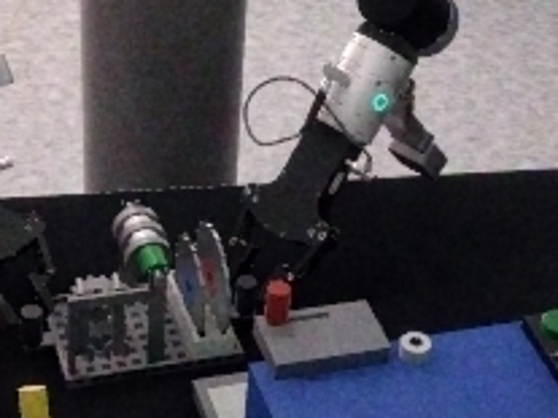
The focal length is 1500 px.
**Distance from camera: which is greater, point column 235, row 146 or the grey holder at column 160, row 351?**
point column 235, row 146

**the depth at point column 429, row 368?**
about 96.1 centimetres

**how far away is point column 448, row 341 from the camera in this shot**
about 98.4 centimetres

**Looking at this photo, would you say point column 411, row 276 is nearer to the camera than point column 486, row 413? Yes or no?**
no

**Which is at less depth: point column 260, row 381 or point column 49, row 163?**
point column 260, row 381

